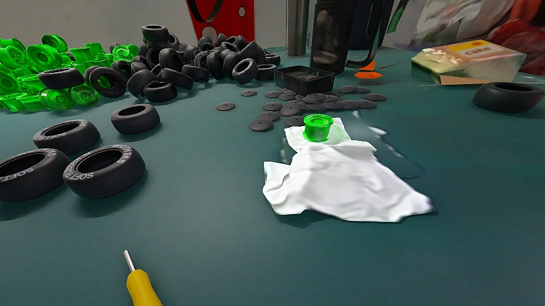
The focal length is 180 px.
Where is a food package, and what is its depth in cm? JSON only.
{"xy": [478, 55], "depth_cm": 25.8}
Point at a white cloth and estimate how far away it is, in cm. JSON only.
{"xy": [318, 186], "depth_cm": 12.0}
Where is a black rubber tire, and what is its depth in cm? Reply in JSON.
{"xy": [43, 173], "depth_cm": 13.7}
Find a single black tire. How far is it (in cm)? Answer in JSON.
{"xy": [487, 98], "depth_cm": 20.4}
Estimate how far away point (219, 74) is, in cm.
36.2
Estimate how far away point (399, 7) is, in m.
0.505
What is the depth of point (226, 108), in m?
0.253
